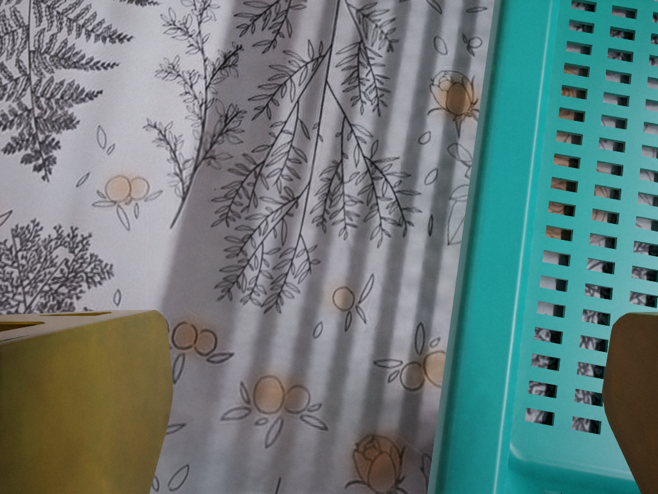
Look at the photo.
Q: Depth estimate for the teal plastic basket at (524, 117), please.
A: 0.121 metres
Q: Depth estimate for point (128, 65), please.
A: 0.240 metres
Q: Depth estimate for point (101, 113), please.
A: 0.236 metres
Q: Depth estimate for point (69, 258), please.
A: 0.225 metres
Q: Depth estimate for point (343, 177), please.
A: 0.231 metres
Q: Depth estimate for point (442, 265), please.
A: 0.224 metres
